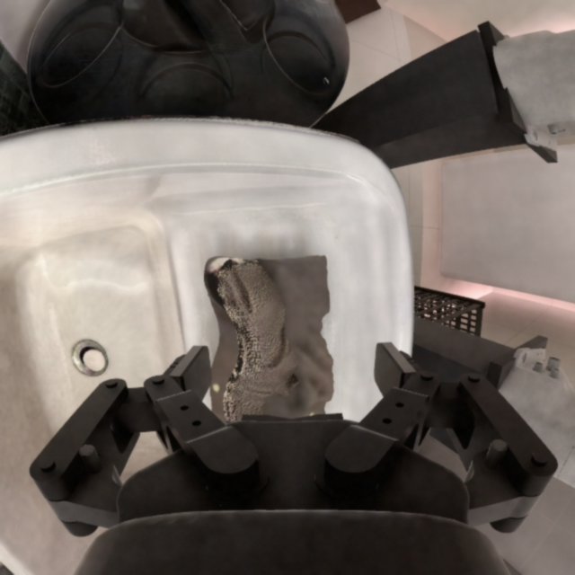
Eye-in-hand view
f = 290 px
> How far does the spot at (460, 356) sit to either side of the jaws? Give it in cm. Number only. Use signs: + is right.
+25.2
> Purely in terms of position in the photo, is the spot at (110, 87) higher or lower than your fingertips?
higher
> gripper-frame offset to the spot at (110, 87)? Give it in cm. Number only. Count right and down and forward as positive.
(-20.5, -24.3, +13.0)
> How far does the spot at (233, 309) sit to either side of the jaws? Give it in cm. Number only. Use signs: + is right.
-4.0
